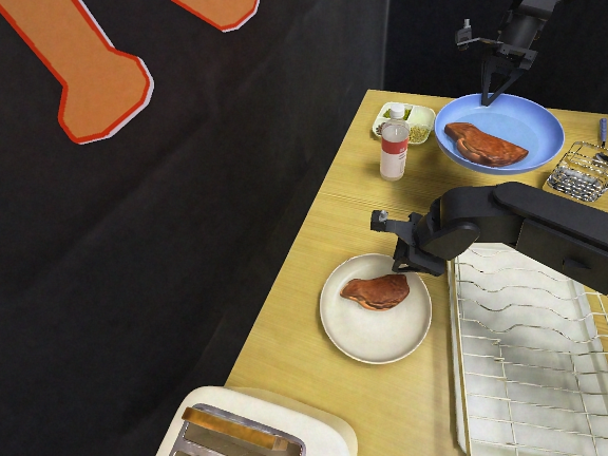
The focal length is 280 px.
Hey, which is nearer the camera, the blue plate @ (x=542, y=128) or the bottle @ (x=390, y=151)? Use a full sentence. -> Of the blue plate @ (x=542, y=128) and the bottle @ (x=390, y=151), the camera is closer to the blue plate.
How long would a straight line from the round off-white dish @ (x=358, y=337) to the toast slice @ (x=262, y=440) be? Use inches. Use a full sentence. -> The Euclidean distance from the round off-white dish @ (x=358, y=337) to the toast slice @ (x=262, y=440) measures 10.3 inches.
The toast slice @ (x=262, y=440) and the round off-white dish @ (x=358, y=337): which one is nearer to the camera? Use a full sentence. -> Comparing the toast slice @ (x=262, y=440) with the round off-white dish @ (x=358, y=337), the nearer to the camera is the toast slice.
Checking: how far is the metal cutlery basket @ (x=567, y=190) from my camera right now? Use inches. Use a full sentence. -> The metal cutlery basket @ (x=567, y=190) lies at roughly 22.5 inches from the camera.
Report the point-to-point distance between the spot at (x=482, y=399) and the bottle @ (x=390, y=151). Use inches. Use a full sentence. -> Going straight from the spot at (x=482, y=399) to the bottle @ (x=390, y=151) covers 20.1 inches.
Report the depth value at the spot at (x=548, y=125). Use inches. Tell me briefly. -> The spot at (x=548, y=125) is at a depth of 17.9 inches.
